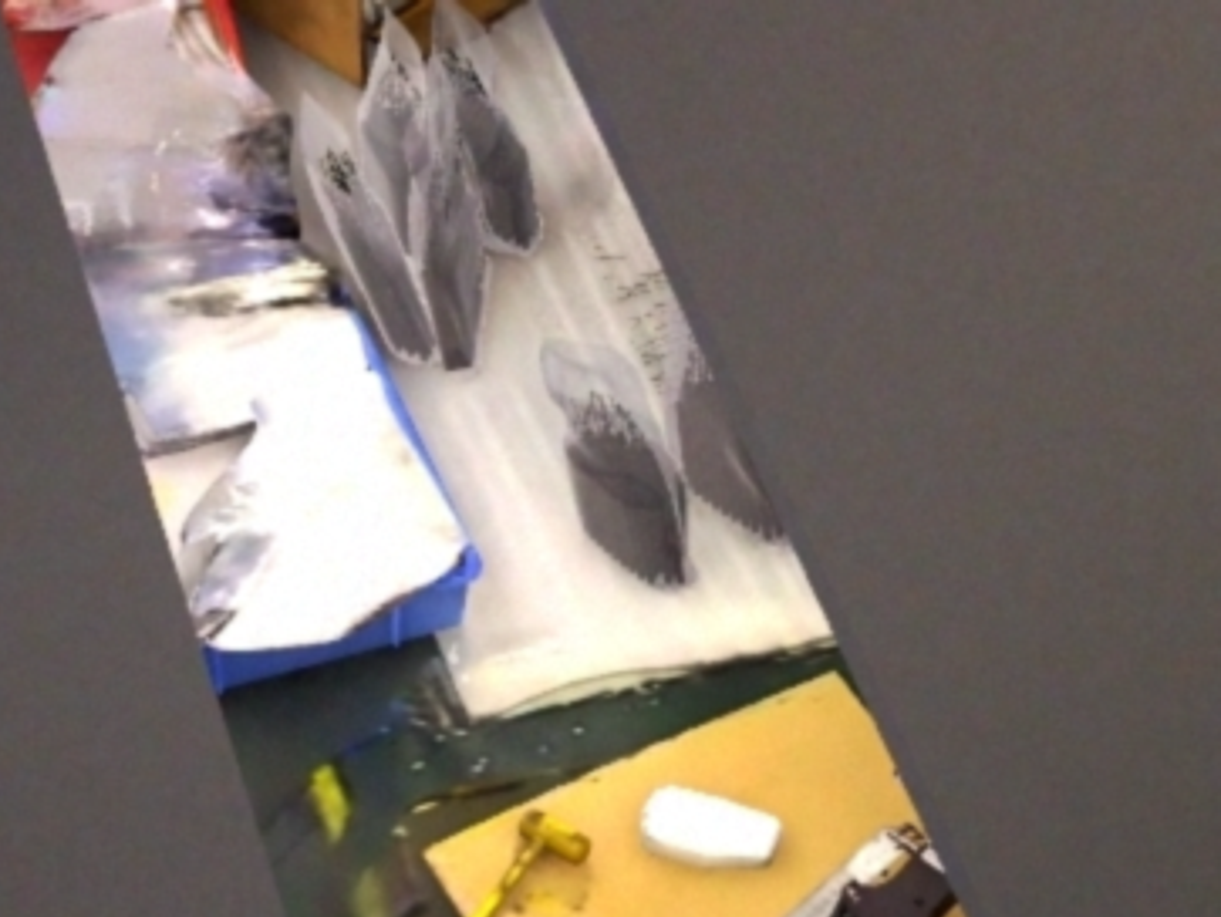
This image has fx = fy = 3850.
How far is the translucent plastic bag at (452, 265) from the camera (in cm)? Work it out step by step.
Real span ≈ 24.0 cm
Endpoints: (416, 111), (478, 373)
Span in pixels = sqrt((478 - 416)^2 + (373 - 111)^2) = 269 px
Depth = focal length * real span / span in pixels = 3850 * 24.0 / 269 = 343.5 cm
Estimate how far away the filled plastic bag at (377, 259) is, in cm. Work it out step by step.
Real span ≈ 25.6 cm
Endpoints: (301, 101), (428, 363)
Span in pixels = sqrt((428 - 301)^2 + (363 - 101)^2) = 291 px
Depth = focal length * real span / span in pixels = 3850 * 25.6 / 291 = 338.7 cm
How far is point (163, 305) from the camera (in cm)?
333.2
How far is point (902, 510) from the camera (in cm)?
178.0
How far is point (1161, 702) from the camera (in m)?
1.697
